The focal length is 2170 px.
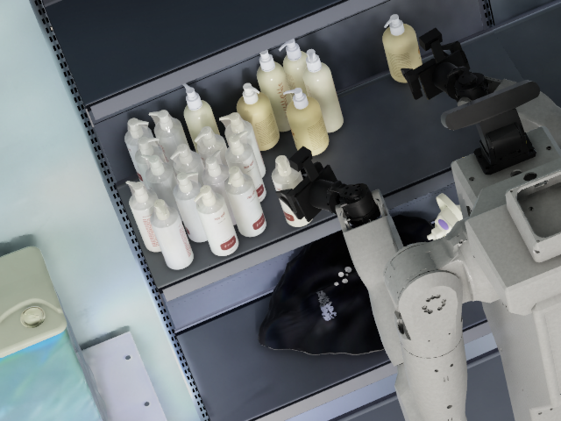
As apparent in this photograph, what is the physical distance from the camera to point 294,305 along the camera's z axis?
4.861 meters

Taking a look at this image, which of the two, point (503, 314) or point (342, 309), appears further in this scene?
point (342, 309)

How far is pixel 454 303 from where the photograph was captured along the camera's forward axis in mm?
3804

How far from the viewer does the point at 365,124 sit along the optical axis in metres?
4.597

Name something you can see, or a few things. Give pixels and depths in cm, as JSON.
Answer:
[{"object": "white pump bottle", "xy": [219, 227], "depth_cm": 436.5}]

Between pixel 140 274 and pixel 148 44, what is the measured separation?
2.848 ft

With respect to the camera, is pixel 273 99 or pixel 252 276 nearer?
pixel 273 99

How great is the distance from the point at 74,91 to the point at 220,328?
2.592ft

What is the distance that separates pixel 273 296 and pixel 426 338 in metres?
1.141

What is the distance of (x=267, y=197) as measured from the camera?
451.4cm

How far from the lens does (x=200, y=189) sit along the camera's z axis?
4.324 meters

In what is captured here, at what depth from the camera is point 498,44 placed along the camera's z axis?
15.333ft

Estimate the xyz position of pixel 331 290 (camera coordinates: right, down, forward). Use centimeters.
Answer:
(11.4, 17.8, 482.1)

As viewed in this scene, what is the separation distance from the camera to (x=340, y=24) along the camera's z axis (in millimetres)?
4565

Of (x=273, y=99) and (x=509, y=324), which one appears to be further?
(x=273, y=99)

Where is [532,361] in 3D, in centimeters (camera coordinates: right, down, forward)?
(44.1, 26.5, 379.8)

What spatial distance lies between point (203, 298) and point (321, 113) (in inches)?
26.07

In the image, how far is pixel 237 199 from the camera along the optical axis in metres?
4.364
